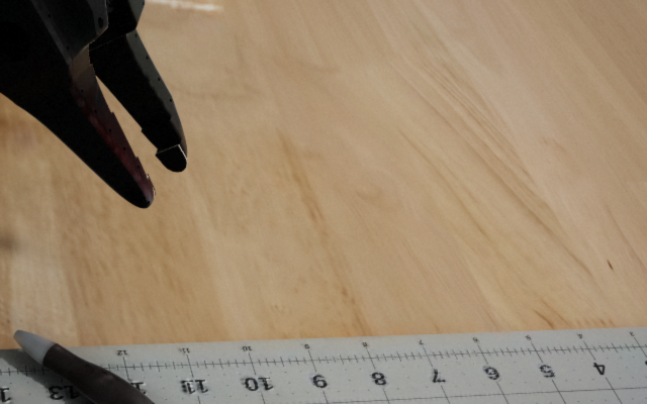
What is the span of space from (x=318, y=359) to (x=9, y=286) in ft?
0.427

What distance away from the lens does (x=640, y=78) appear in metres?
0.867

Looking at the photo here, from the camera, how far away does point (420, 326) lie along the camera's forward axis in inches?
25.20

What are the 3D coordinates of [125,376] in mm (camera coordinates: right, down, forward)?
(-76, 67, 576)

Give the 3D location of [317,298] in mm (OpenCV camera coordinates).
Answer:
(-2, 42, 642)

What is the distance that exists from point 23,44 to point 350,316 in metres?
0.191

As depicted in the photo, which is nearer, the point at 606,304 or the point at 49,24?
the point at 49,24

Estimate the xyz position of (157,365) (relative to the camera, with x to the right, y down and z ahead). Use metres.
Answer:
(-0.065, 0.064, 0.585)

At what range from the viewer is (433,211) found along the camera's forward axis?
71.4 centimetres

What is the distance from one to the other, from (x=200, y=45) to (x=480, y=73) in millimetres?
158

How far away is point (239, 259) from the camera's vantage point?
654 mm

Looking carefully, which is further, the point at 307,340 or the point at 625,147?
the point at 625,147

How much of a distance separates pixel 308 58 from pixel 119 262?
21.8cm

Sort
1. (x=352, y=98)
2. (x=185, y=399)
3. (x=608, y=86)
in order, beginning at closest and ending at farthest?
1. (x=185, y=399)
2. (x=352, y=98)
3. (x=608, y=86)

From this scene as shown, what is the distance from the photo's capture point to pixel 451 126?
781 millimetres

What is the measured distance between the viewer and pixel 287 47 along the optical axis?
0.816 m

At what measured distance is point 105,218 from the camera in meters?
0.660

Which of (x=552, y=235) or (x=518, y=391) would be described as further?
(x=552, y=235)

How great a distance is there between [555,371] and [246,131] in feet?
0.673

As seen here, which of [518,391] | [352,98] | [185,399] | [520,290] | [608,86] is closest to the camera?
[185,399]

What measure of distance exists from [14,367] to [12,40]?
127 mm

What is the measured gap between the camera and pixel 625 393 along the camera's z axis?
62.6 centimetres

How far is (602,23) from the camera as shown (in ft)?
3.006
